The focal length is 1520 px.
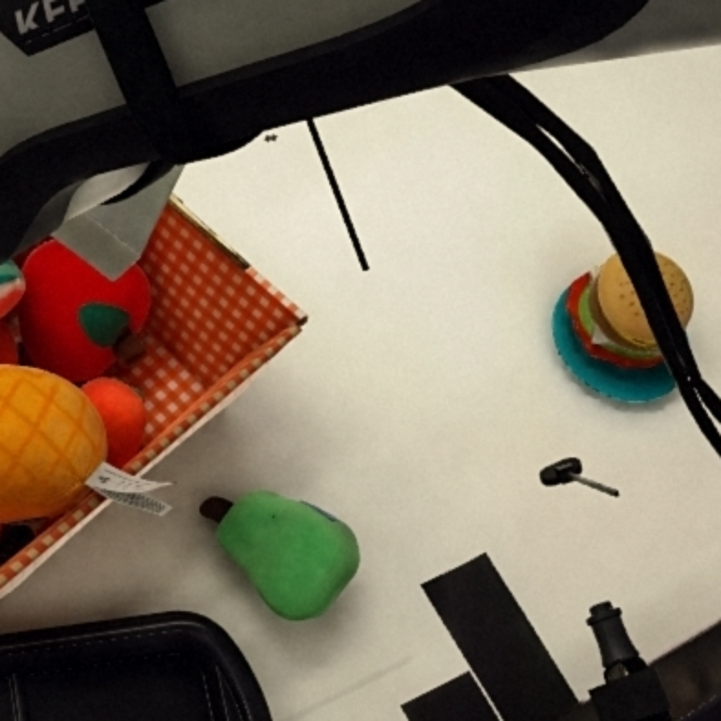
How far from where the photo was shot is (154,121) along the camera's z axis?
1.062ft

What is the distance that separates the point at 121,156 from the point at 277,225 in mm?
690

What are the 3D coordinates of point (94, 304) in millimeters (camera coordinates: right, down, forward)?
(-153, -32, 868)

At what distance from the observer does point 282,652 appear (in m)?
0.883

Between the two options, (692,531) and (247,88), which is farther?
(692,531)

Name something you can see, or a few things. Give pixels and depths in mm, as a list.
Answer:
- black grill pan [145,707]: 844 mm
- green pear plush toy [308,581]: 851 mm

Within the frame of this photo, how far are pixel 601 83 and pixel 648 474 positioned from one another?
1.085 ft

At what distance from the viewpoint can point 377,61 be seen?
293 millimetres

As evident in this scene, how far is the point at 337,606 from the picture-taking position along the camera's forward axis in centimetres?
90.6

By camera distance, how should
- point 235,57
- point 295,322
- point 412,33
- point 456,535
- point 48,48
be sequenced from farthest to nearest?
1. point 456,535
2. point 295,322
3. point 48,48
4. point 235,57
5. point 412,33

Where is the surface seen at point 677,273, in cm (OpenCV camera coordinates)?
(20.8, -5.7, 101.2)

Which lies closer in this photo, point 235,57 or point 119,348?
point 235,57

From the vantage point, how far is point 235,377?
0.846 meters

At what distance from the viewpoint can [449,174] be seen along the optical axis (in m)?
1.091

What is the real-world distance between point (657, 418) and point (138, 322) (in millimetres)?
360

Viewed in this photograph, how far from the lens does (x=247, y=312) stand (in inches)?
35.44

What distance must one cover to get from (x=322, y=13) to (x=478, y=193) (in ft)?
2.630

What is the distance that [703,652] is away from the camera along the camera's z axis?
1833mm
